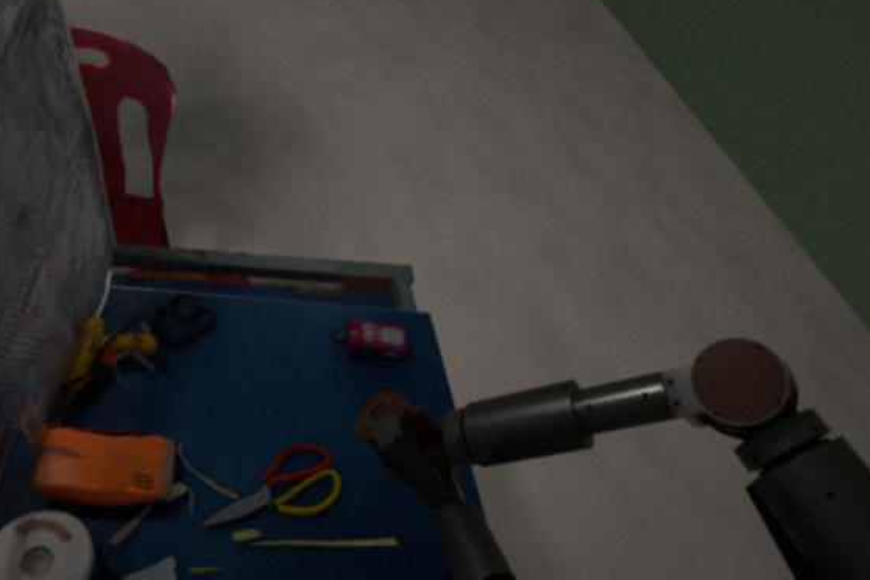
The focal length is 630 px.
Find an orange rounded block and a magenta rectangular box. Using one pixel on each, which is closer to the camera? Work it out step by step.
Orange rounded block: pixel (94, 473), depth ~ 81.2 cm
Magenta rectangular box: pixel (376, 340), depth ~ 109.7 cm
Depths: 81.2 < 109.7
Closer to the camera: orange rounded block
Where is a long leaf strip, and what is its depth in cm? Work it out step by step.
Location: (262, 543)
Edge pixels: (260, 541), (396, 541)
Span in the image = 396 - 260 = 136 px
True span ~ 19.2 cm
Distance = focal length * true span / span in the image = 630 * 19.2 / 136 = 88.9 cm
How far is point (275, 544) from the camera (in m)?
0.860
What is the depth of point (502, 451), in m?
0.674
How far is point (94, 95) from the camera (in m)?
1.631
